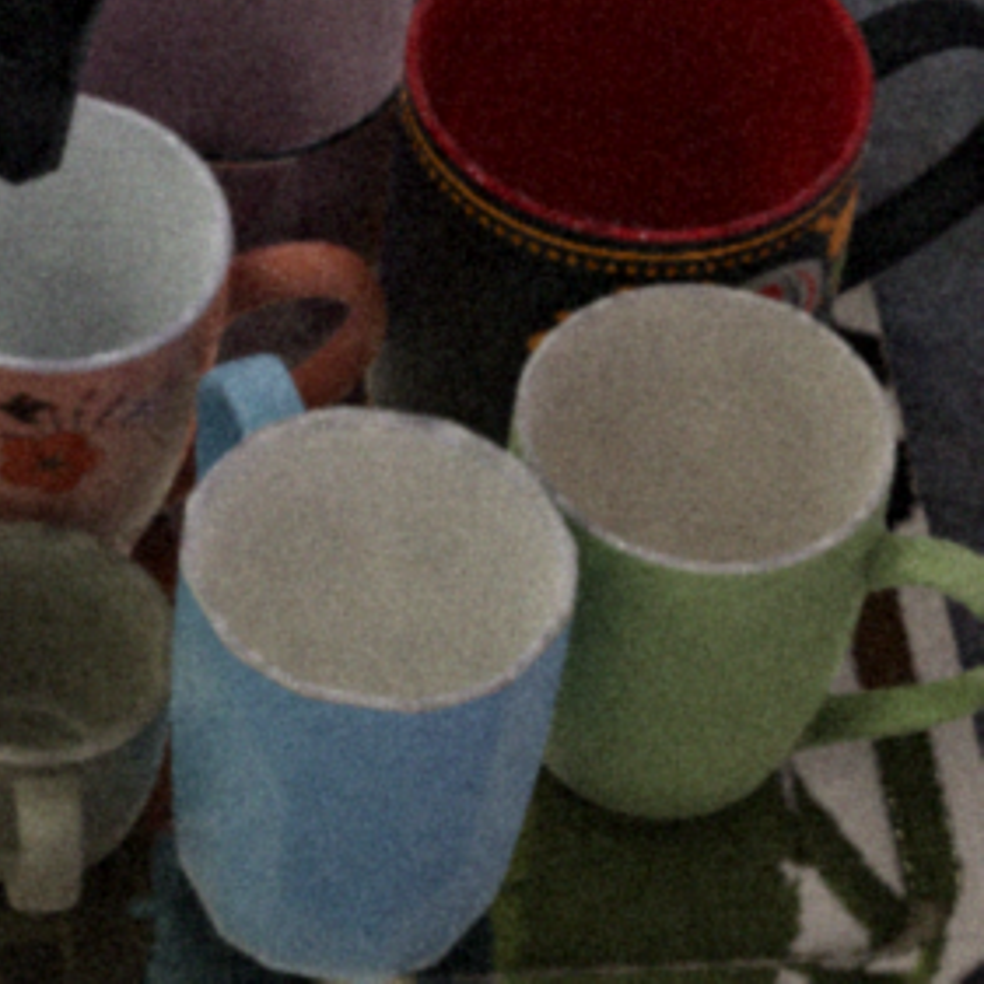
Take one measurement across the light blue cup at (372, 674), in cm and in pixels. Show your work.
Physical size ≈ 8.1 cm
Endpoints: (171, 653), (556, 695)
Size in pixels = √((556 − 171)² + (695 − 653)²) = 387 px
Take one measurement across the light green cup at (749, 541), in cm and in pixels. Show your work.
Physical size ≈ 10.6 cm
Endpoints: (721, 287), (775, 766)
Size in pixels = √((775 − 721)² + (766 − 287)²) = 482 px
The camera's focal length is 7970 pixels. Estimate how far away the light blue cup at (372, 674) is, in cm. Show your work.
Distance from the camera = focal length × physical size ÷ size in pixels = 7970 × 8.1 ÷ 387 = 166.8 cm
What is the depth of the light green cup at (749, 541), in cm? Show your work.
Distance from the camera = focal length × physical size ÷ size in pixels = 7970 × 10.6 ÷ 482 = 175.3 cm
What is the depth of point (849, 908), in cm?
174.7
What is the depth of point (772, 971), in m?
1.721
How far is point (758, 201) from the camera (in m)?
1.833
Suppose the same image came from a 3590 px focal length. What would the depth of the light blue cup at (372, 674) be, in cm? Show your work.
Distance from the camera = focal length × physical size ÷ size in pixels = 3590 × 8.1 ÷ 387 = 75.1 cm
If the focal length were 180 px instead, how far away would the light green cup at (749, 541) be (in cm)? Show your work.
Distance from the camera = focal length × physical size ÷ size in pixels = 180 × 10.6 ÷ 482 = 4.0 cm
